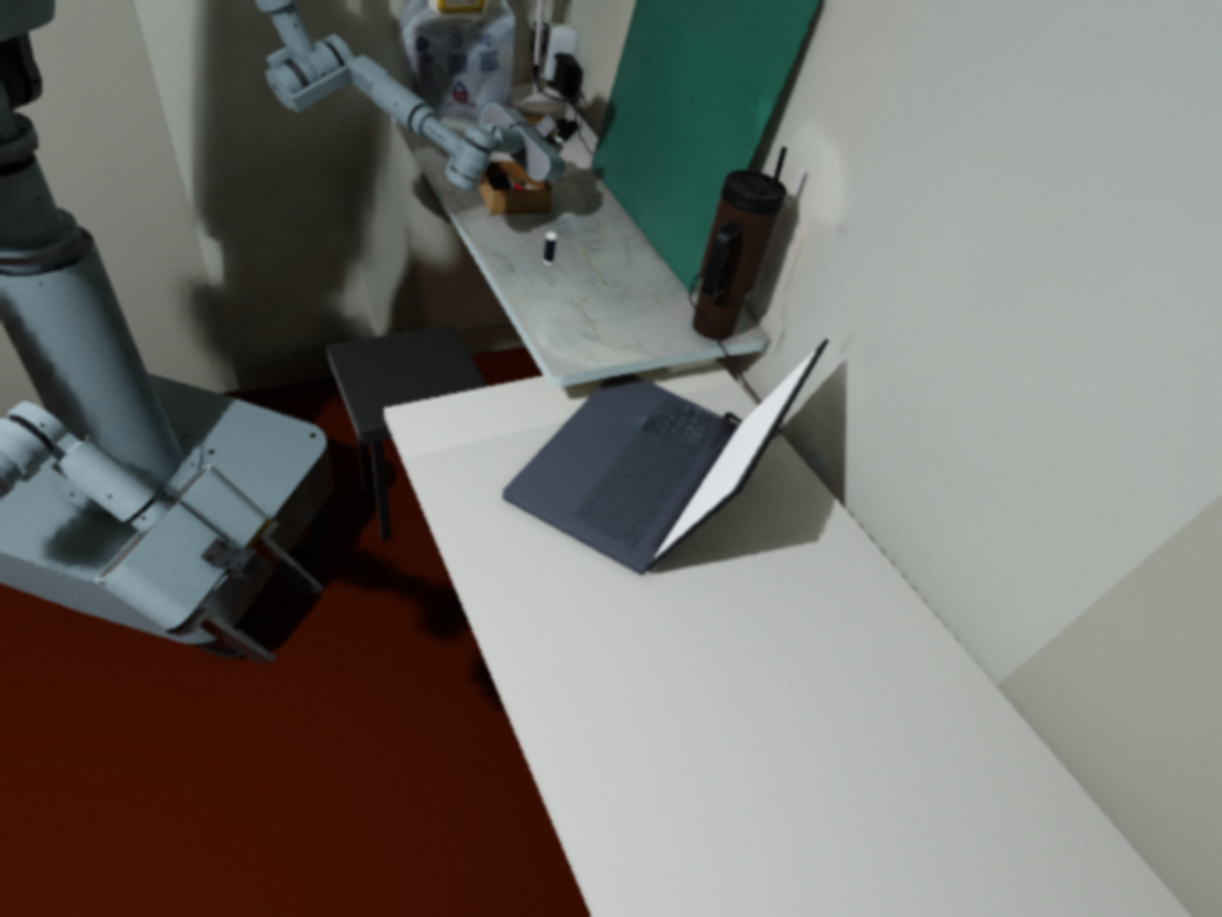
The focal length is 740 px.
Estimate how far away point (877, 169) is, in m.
1.042
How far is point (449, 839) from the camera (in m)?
1.449
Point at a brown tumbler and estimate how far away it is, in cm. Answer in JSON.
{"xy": [730, 266], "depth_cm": 118.7}
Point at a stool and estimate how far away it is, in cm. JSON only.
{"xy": [398, 371], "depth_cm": 166.9}
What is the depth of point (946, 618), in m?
1.084
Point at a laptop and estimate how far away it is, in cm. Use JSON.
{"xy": [674, 457], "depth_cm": 117.5}
